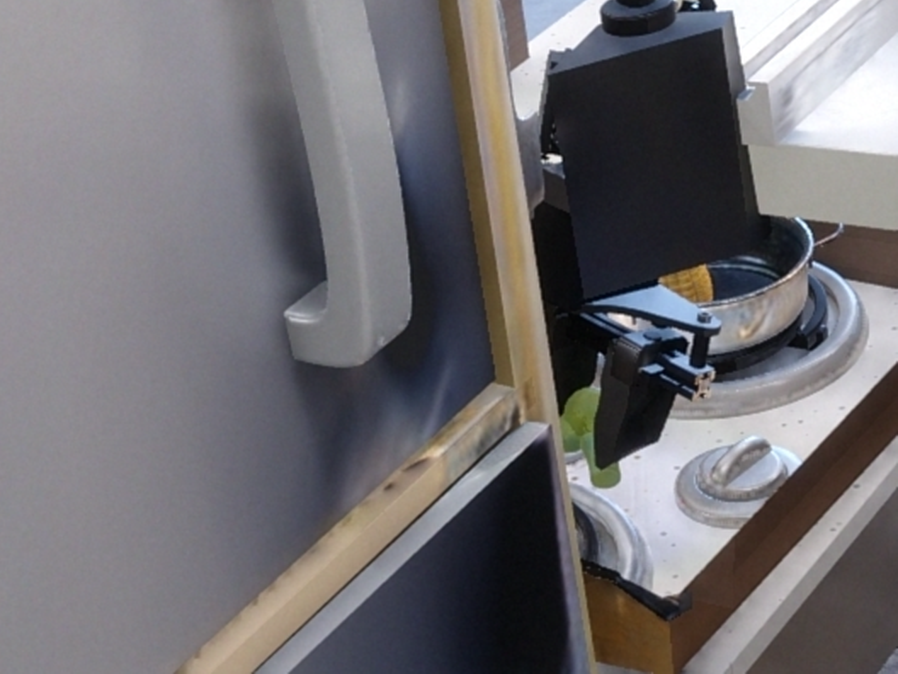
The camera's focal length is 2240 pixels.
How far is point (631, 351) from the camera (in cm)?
79.5
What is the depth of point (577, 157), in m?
0.622
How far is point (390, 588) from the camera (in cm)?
62.3
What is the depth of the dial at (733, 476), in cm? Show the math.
Physical span ≈ 3.5 cm
Opposite edges: (701, 490), (780, 457)
Span in the image = √((780 - 701)² + (490 - 457)²) = 86 px
Distance = focal length × physical span / span in the image = 2240 × 3.5 / 86 = 91.2 cm
